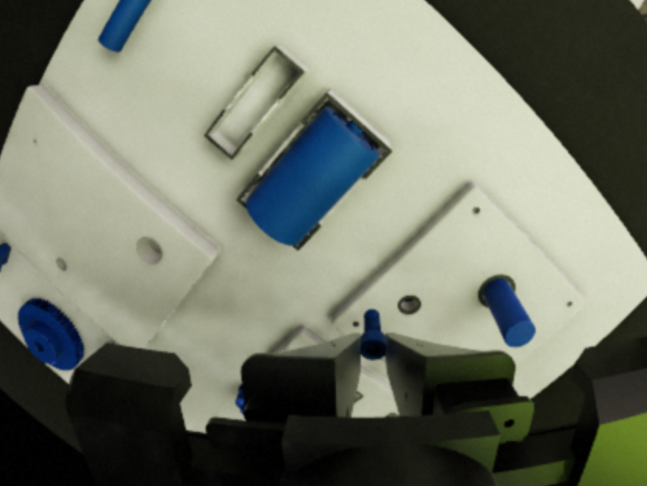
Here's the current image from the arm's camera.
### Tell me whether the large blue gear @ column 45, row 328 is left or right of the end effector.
left

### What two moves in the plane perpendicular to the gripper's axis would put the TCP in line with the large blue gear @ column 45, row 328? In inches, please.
left 9.2 in, down 1.4 in

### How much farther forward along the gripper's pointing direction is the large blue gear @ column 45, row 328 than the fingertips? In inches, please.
around 1.5 in

